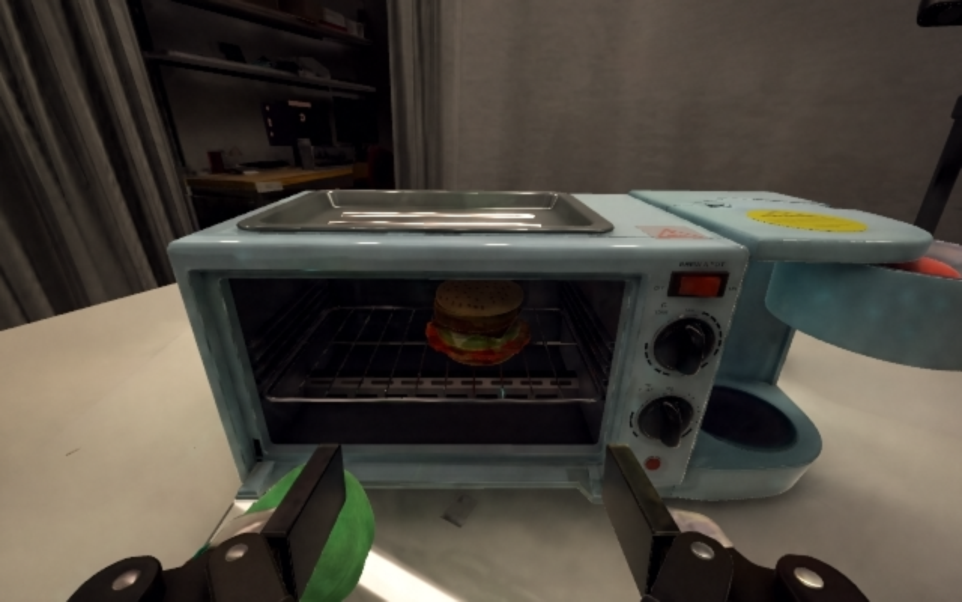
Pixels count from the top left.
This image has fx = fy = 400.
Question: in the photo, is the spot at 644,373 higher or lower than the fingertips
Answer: higher

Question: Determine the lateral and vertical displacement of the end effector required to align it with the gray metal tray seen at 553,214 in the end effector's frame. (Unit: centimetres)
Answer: right 6.4 and up 7.6

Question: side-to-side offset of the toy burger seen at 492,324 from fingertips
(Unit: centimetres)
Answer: right 1.1

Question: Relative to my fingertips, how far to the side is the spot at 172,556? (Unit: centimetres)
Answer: left 20.2

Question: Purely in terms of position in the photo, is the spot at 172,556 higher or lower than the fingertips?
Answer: lower

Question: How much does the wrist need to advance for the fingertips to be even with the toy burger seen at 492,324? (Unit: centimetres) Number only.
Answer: 14.8

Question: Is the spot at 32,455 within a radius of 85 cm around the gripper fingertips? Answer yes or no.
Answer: yes

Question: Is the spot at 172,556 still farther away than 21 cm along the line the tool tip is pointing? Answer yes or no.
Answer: no

